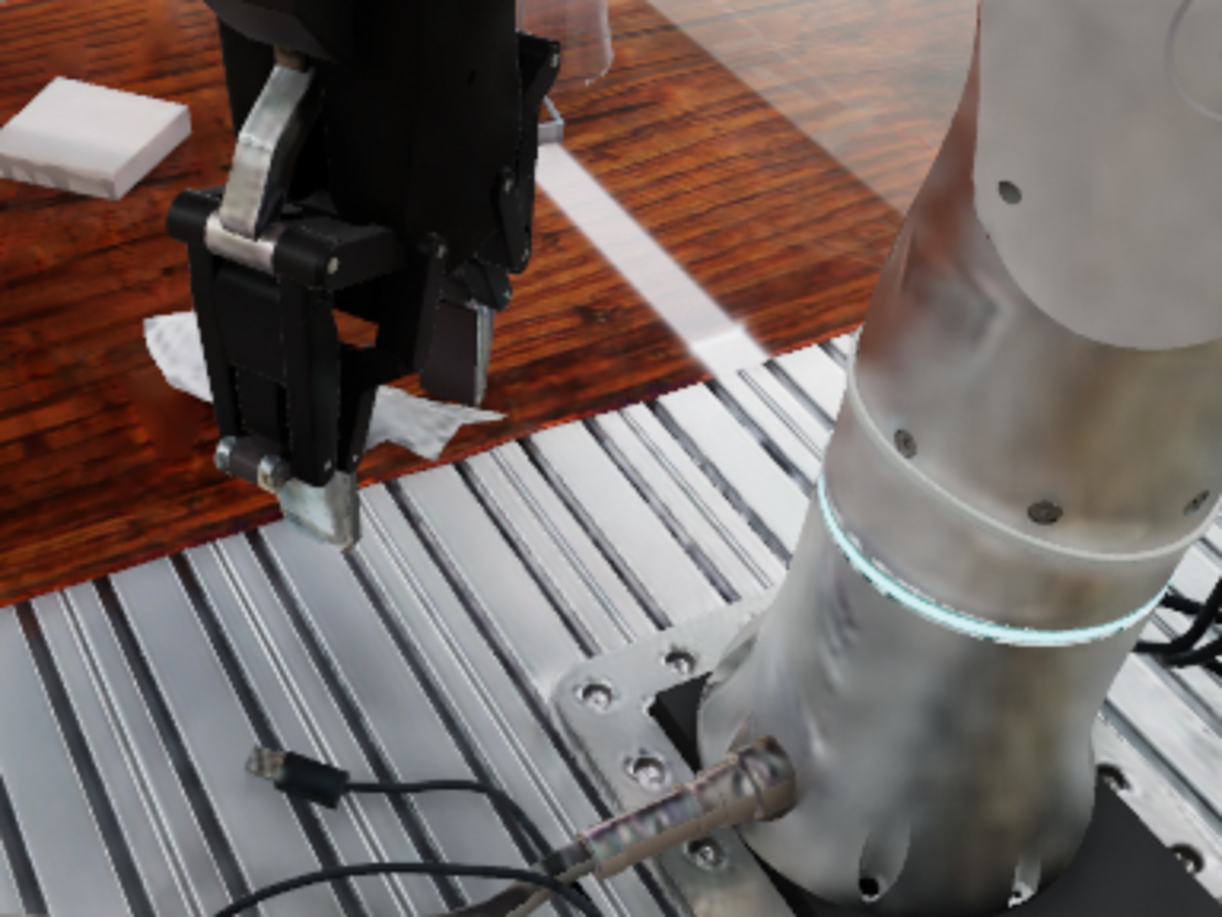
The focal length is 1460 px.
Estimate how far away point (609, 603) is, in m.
0.727
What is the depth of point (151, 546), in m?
0.750
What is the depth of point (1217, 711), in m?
0.683
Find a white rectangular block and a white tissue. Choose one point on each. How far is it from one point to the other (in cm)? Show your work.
White rectangular block: at (119, 141), depth ≈ 96.2 cm
White tissue: at (421, 428), depth ≈ 40.0 cm
Offset across the image ≈ 30.9 cm
Depth offset = 96.2 − 40.0 = 56.2 cm
Distance = √(offset across the image² + depth offset²) = √(30.9² + 56.2²) = 64.1 cm
